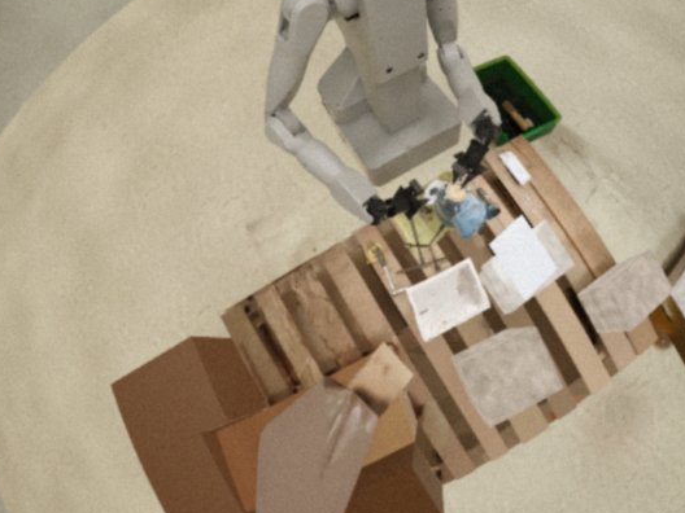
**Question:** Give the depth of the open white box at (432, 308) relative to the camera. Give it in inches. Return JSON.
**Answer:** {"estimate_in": 48.2}

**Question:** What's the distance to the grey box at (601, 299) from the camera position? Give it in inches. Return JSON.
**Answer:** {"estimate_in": 37.3}

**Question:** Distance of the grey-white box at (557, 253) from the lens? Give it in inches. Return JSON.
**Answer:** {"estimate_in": 37.1}

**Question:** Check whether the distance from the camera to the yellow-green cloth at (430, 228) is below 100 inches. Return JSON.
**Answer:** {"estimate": true}

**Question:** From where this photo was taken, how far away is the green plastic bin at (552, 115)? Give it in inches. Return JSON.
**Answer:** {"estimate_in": 57.5}

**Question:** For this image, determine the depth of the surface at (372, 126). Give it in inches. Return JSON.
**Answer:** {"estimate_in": 59.0}

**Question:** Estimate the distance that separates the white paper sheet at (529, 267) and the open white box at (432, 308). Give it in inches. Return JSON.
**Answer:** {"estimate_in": 15.3}

